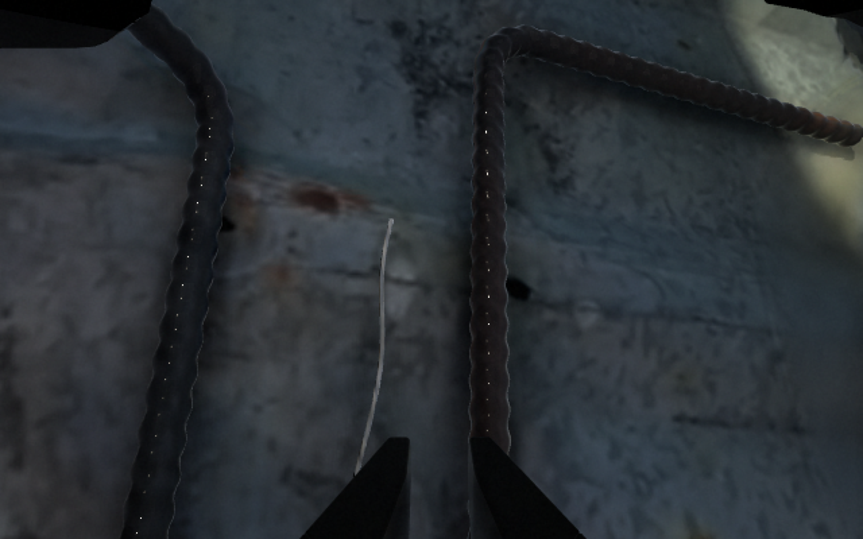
Going 78 millimeters along the direction the fingers point: short of the brown rebar near 487,192 still?
=> yes
Determine whether the gripper is lined up with the grey rebar near 184,314 to a tolerance of 46 millimeters.
=> no
Vertically, in the tool's frame, how far is it from the tool tip's line to the brown rebar near 487,192?
=> Shift 32 millimeters up to line up.
I need to point straight at the spot at 805,124. How much left/right, how much up/down?
=> 170 millimeters right and 44 millimeters up to line up with the spot at 805,124.
Q: how far are the fingertips from the spot at 504,299?
=> approx 77 millimeters
